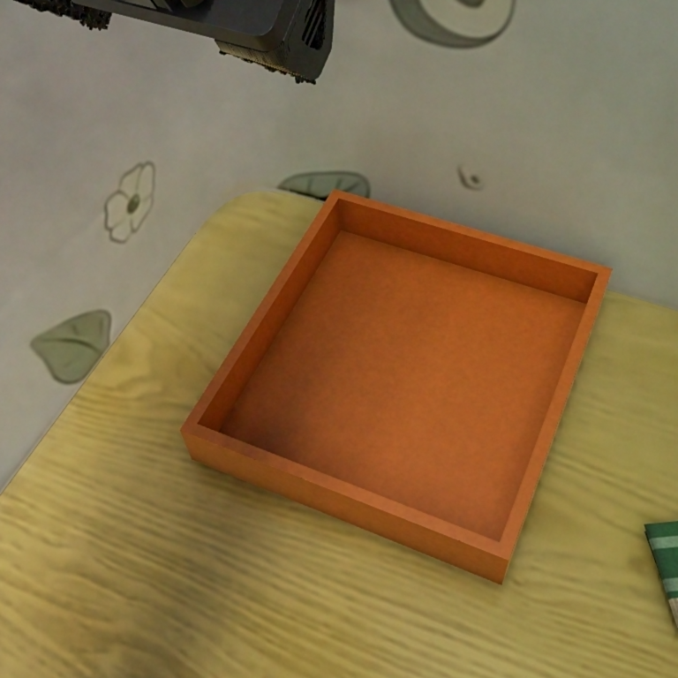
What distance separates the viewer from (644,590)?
1.635 feet

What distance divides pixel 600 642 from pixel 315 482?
0.606 ft

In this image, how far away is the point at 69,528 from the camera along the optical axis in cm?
54.0

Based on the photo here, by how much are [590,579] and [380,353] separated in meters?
0.203

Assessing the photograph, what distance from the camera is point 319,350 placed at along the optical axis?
1.986 ft

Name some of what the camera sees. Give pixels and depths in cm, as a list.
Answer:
- box [463, 402]: 57.4 cm

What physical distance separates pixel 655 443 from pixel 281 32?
418mm

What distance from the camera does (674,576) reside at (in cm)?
49.2

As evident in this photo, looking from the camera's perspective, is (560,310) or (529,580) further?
(560,310)

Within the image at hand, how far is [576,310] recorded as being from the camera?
615mm

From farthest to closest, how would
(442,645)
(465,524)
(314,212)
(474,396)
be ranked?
1. (314,212)
2. (474,396)
3. (465,524)
4. (442,645)

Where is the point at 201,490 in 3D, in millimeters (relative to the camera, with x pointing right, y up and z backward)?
(-88, -98, -551)

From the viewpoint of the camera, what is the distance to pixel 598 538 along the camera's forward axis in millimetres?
518

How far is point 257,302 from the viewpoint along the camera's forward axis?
640mm

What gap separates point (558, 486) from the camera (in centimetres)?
53.9

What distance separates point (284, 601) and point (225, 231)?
1.005 feet

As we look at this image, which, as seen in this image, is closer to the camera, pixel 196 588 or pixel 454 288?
pixel 196 588

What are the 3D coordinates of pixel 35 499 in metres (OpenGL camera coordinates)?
(-0.196, -0.104, -0.553)
